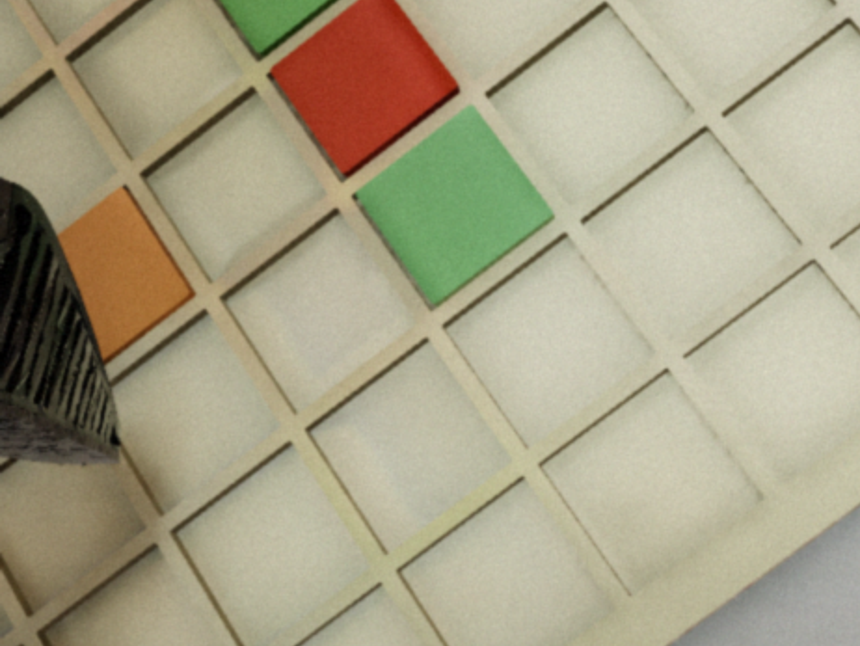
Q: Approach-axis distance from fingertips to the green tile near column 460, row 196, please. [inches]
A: About 1.0 in
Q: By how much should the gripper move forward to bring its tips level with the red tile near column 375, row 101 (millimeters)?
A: About 27 mm
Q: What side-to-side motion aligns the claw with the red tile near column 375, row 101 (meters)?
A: 0.034 m to the right
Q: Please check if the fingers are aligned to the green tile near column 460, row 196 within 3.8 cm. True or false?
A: False
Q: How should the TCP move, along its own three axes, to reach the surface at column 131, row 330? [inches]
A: 0.3 in to the left; 1.6 in up; 1.2 in forward
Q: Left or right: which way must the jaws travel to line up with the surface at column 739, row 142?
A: Right
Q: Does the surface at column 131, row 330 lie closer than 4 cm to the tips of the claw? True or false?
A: False
